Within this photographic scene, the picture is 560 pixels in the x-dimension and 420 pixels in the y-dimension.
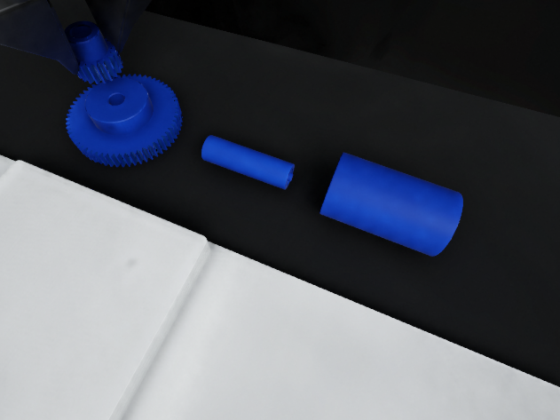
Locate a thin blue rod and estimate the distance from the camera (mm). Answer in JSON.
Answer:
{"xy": [213, 150], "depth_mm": 176}

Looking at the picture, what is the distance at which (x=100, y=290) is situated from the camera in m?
0.134

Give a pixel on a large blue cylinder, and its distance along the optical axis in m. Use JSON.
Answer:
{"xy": [363, 186], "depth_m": 0.148}

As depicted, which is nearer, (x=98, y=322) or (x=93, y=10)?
(x=98, y=322)

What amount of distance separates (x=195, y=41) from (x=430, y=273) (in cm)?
21.6

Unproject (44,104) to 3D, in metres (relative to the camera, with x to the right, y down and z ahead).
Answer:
(-0.146, -0.065, 0.203)

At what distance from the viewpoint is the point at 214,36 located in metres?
0.238

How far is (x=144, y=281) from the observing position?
136mm

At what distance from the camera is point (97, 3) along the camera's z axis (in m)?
0.141

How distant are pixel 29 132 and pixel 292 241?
6.58 inches

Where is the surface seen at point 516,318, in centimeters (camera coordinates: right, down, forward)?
(11.2, 5.1, 15.6)

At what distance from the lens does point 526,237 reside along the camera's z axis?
17.6 cm

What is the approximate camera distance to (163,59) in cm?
22.5

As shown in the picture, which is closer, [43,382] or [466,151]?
[43,382]

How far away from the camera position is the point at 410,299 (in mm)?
158

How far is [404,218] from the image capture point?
14.6cm

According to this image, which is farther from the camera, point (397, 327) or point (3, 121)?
point (3, 121)

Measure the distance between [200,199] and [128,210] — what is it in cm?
3.8

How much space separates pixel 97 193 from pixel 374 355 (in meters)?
0.145
